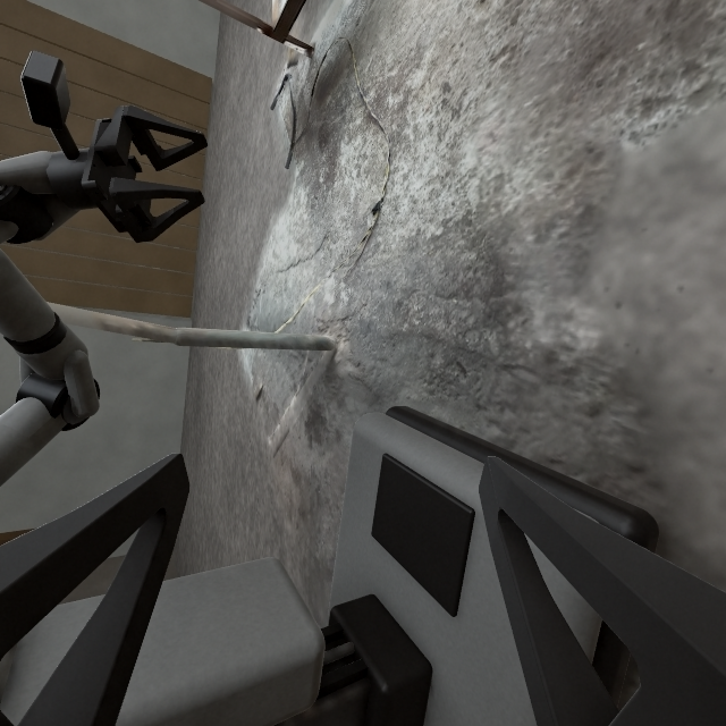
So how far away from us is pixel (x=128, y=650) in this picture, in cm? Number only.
8.6

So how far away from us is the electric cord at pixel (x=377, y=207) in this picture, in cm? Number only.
103.7

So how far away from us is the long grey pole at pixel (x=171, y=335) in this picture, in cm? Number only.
97.3

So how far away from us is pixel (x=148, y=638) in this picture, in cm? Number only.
39.0

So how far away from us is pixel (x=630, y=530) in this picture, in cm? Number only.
42.3

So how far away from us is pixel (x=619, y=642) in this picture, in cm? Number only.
43.5

